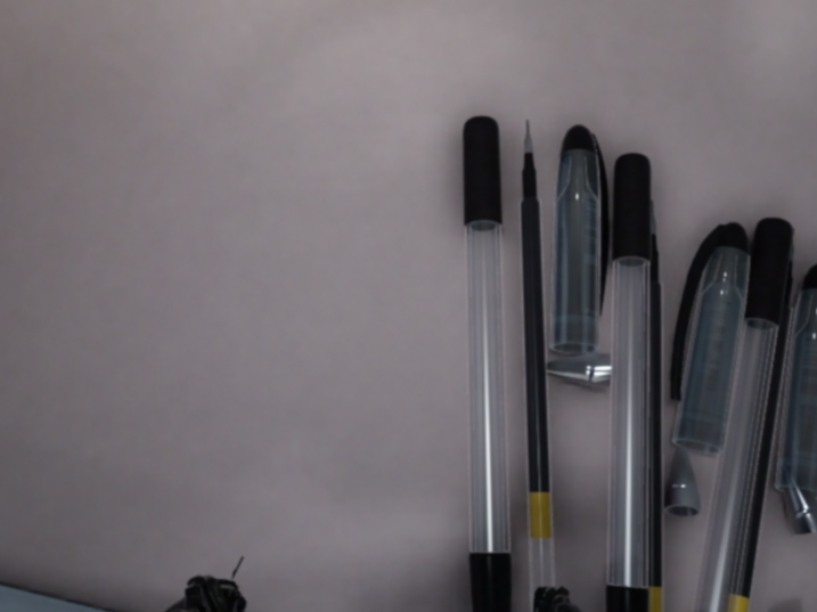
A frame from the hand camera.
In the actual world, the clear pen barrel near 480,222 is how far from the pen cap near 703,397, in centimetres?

6.7 centimeters

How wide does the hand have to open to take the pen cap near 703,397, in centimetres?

1.6 centimeters

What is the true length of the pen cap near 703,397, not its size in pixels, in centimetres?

5.8 centimeters

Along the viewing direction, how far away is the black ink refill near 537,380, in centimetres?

20.4 centimeters

